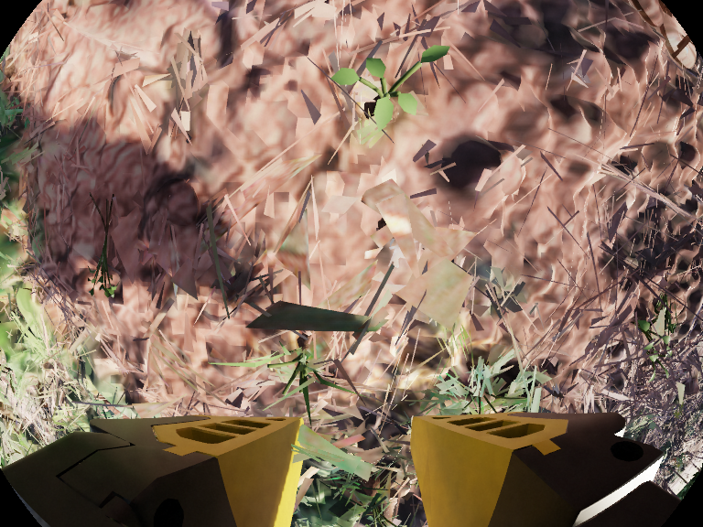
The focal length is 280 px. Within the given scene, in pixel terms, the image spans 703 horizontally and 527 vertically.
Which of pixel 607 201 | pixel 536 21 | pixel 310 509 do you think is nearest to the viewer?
pixel 536 21

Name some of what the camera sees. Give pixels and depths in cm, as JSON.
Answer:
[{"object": "tiny green weed", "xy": [351, 75], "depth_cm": 7.5}, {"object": "green grass tuft", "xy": [306, 368], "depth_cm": 10.6}]

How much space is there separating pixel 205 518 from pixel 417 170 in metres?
0.135

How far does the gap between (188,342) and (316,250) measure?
3.18 inches

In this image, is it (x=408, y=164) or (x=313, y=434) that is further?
(x=408, y=164)

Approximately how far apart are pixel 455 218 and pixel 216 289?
12.2 centimetres

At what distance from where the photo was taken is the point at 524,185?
4.63 inches

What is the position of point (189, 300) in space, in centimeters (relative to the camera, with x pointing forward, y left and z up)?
(13.0, 8.5, -2.0)

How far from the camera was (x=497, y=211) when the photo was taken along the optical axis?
12.1cm

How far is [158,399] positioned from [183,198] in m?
0.125

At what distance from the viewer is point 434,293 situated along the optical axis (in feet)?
0.305

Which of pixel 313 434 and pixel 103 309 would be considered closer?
pixel 313 434

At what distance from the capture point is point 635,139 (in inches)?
3.38

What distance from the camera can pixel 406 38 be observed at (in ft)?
0.294

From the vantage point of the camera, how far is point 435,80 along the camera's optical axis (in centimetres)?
9.8

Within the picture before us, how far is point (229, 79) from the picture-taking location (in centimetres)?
10.3

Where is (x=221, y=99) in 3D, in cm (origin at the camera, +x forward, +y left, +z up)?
(10.5, 6.1, 7.6)

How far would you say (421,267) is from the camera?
121mm
